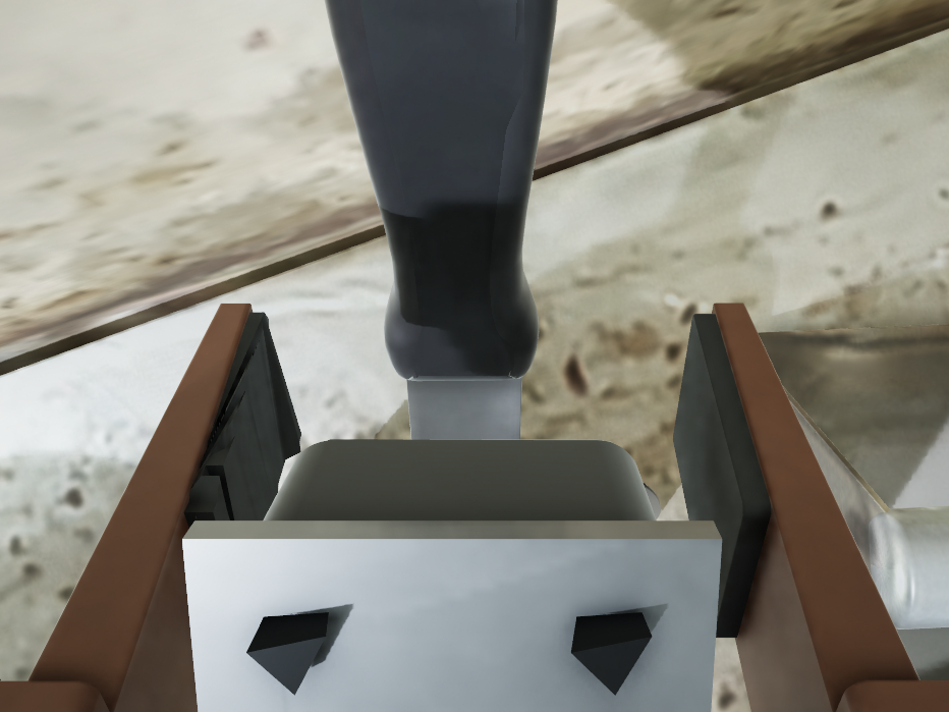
range to the spot at (x=46, y=454): 32.4 cm
TCP lateral offset to the spot at (x=70, y=343): Left by 16.1 cm
L/R of the spot at (x=46, y=454) w.r.t. gripper: Left
fingertip distance (the spot at (x=428, y=263)): 3.1 cm
the spot at (x=70, y=343) forward offset from the fingertips along the gripper's axis: 17.2 cm
